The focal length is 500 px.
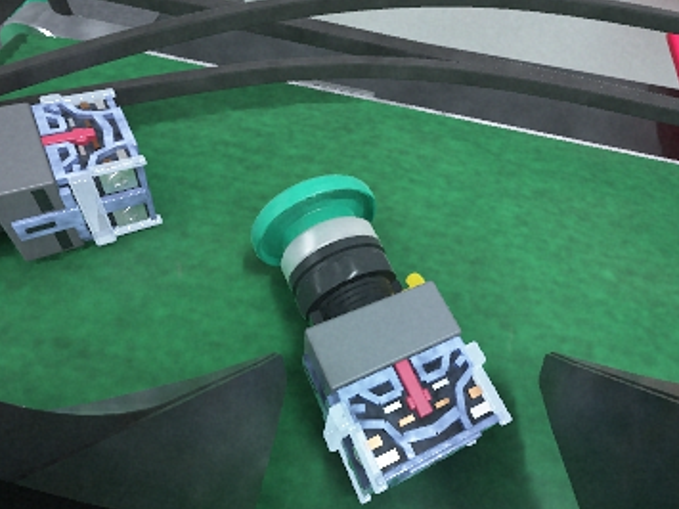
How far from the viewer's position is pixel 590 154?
20.7 cm

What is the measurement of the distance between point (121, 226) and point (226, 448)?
10.2 centimetres

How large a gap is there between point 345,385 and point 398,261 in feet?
0.216

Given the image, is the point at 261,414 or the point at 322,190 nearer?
the point at 261,414

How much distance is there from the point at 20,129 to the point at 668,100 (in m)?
0.236

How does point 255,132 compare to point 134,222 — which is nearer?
point 134,222

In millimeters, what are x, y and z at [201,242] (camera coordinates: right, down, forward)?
(-45, -4, 173)

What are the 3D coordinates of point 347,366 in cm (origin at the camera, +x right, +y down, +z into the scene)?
(0.2, 2.6, 11.6)

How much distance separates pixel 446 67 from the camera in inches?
7.86

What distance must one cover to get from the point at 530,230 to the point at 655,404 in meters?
0.116

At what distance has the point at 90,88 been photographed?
180 mm

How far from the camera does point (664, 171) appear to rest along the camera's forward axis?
203 mm

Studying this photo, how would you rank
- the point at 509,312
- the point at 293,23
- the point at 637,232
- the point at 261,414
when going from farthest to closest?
the point at 293,23 → the point at 637,232 → the point at 509,312 → the point at 261,414

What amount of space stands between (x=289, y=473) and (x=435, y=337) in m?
0.053

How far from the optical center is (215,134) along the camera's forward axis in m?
0.201

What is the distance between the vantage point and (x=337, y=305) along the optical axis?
0.130 meters

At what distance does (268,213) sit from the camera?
137 mm

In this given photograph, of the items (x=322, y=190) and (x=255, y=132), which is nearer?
(x=322, y=190)

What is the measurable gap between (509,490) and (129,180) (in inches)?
5.56

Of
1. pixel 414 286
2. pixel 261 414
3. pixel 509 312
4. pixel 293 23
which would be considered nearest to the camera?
pixel 261 414

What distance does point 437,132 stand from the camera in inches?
8.23

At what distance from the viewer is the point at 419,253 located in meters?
0.173

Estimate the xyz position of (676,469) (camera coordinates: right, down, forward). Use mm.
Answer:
(49, 32, 68)
